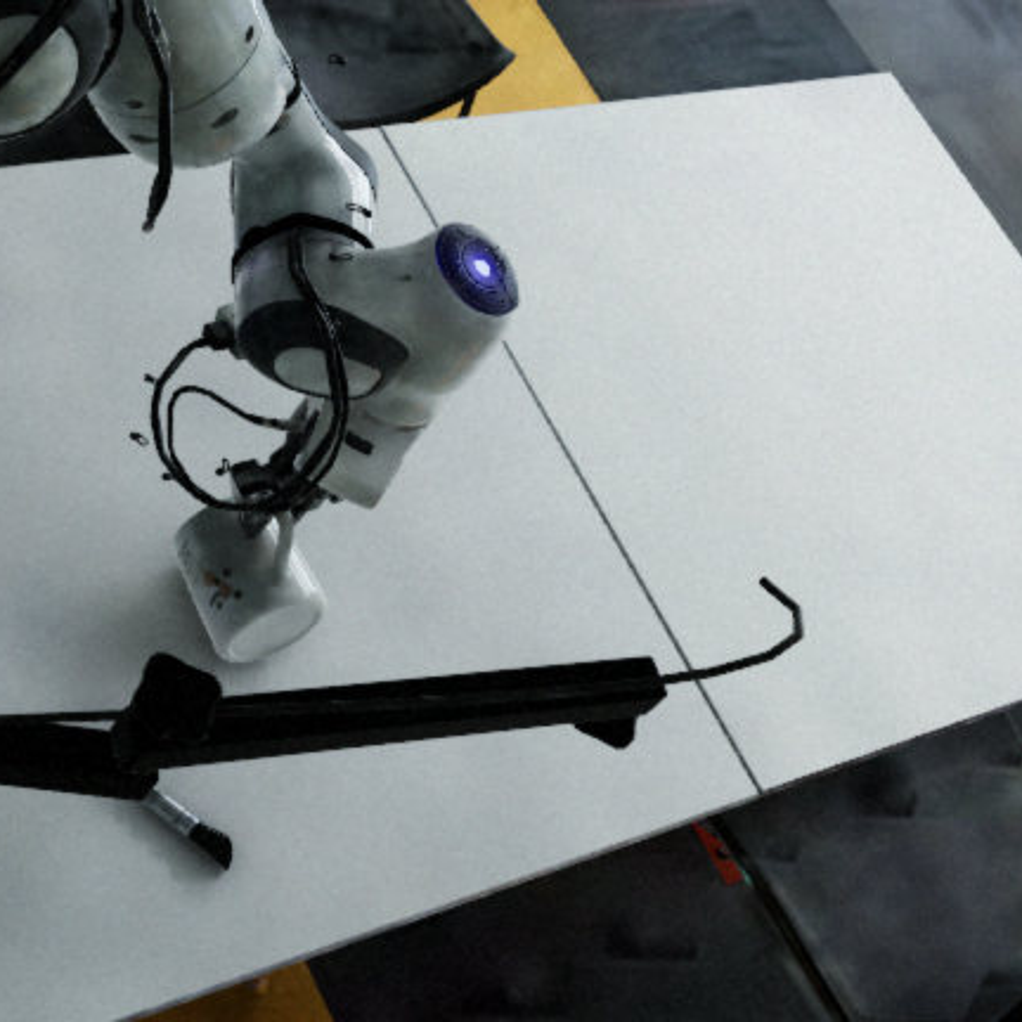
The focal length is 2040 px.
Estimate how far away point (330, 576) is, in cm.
171.8
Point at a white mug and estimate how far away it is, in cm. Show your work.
Pixel: (254, 616)
Opposite edges: (194, 599), (302, 555)
Size in pixels = √((302 − 194)² + (599 − 555)²) = 117 px
Physical size ≈ 9.2 cm
Distance = focal length × physical size / size in pixels = 2040 × 9.2 / 117 = 160.4 cm
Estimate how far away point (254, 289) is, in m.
1.30
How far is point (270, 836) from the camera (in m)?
1.56
